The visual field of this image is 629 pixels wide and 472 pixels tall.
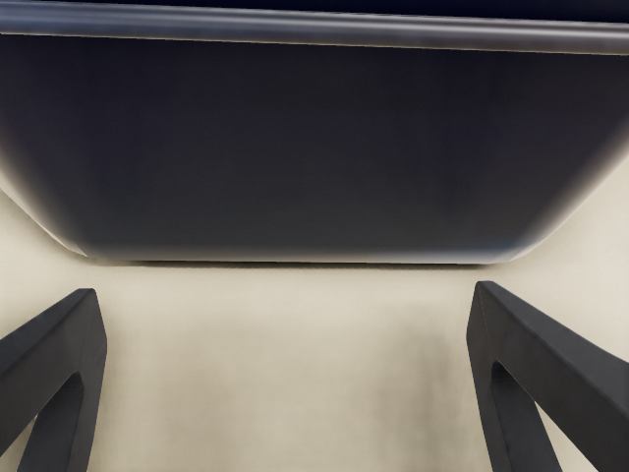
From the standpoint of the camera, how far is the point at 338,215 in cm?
11.7

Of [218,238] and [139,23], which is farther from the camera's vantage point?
[218,238]

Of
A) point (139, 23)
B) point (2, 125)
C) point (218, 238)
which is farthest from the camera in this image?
point (218, 238)

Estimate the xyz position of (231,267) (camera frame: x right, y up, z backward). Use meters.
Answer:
(-0.018, -0.007, -0.137)

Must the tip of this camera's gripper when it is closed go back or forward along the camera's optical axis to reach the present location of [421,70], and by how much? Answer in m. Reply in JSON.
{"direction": "back", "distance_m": 0.034}

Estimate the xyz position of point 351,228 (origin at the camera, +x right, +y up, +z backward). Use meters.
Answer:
(0.007, 0.001, -0.120)

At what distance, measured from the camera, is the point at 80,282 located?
13.3 cm

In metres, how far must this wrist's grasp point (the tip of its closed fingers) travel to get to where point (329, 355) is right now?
0.019

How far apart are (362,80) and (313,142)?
0.052 ft

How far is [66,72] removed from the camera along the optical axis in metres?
0.084

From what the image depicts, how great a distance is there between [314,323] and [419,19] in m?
0.074

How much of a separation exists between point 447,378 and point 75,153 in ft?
0.271

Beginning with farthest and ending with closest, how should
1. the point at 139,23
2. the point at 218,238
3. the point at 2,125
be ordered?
the point at 218,238 → the point at 2,125 → the point at 139,23

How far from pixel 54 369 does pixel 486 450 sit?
0.081 metres

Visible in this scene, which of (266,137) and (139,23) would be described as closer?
(139,23)

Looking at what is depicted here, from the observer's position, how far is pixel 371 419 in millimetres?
126

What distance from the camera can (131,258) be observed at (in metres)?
0.128

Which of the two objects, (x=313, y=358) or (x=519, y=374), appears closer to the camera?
(x=519, y=374)

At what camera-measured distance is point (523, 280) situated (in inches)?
5.52

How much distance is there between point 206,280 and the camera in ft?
0.443

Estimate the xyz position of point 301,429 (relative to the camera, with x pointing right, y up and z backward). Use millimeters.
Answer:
(-3, -37, -125)

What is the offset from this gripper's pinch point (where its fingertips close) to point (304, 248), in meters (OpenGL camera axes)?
(0.003, 0.011, -0.008)

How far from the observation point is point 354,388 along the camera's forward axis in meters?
0.128

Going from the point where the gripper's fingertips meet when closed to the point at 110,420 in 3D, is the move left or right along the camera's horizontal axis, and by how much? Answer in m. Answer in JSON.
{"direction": "left", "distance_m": 0.034}

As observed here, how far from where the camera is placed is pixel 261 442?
123 millimetres

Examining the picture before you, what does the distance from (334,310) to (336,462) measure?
30mm
